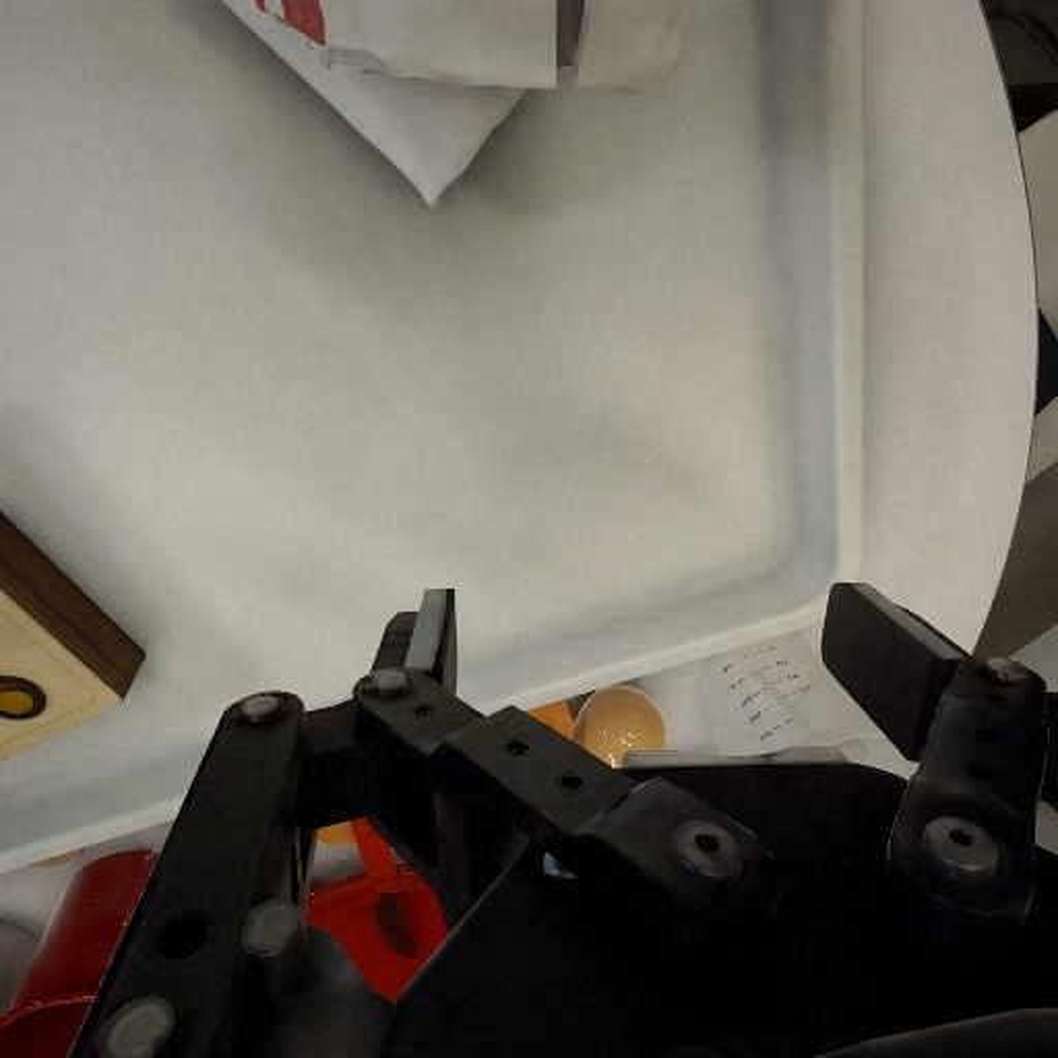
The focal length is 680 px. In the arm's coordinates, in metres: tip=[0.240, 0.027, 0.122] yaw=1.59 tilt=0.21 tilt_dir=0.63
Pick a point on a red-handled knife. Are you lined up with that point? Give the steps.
Red-handled knife: at (383, 858)
Where the gripper would land: (537, 414)
Error right in the picture ≈ -0.082 m
Error up in the picture ≈ -0.221 m
Picture right, in the arm's axes = (cos(yaw), sin(yaw)) = (cos(1.59), sin(1.59)) = (-0.019, 1.000)
Picture up, in the arm's axes = (-sin(yaw), cos(yaw)) = (-1.000, -0.019)
Move = error right · picture right + error up · picture up = -0.082 · (-0.019, 1.000) + (-0.221) · (-1.000, -0.019) = (0.223, -0.078) m
New position = tip + move = (0.240, 0.027) + (0.223, -0.078) = (0.463, -0.051) m
Length of the move = √(0.223² + (-0.078)²) = 0.236 m
Lined up (within 0.02 m)? 0.236 ≥ 0.02, so no
